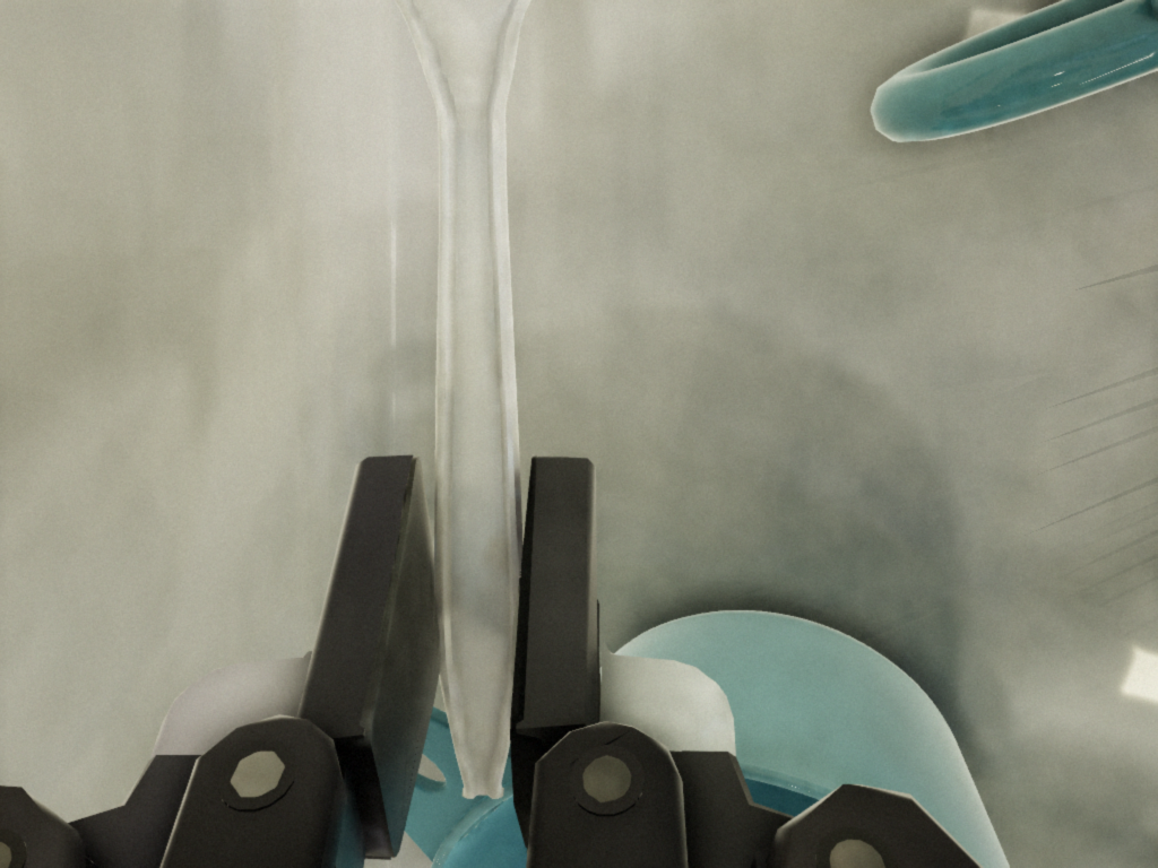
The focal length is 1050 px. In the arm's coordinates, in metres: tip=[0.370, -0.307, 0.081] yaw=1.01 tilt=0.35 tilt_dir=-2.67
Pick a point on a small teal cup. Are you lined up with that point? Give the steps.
Small teal cup: at (1042, 71)
Spot straight below the gripper: (625, 321)
Gap right in the image ~ 0.052 m
Gap up in the image ~ 0.050 m
Image right, in the arm's axes = (cos(yaw), sin(yaw)) = (cos(1.01), sin(1.01)) = (0.532, 0.847)
Image up, in the arm's axes = (-sin(yaw), cos(yaw)) = (-0.847, 0.532)
Move = gap right * image right + gap up * image up = 0.052 * (0.532, 0.847) + 0.050 * (-0.847, 0.532) = (-0.015, 0.071) m
Target = tip + move = (0.370, -0.307) + (-0.015, 0.071) = (0.355, -0.236) m
Length of the move = sqrt((-0.015)**2 + 0.071**2) = 0.073 m
Lined up (within 0.02 m)? 0.073 >= 0.02, so no
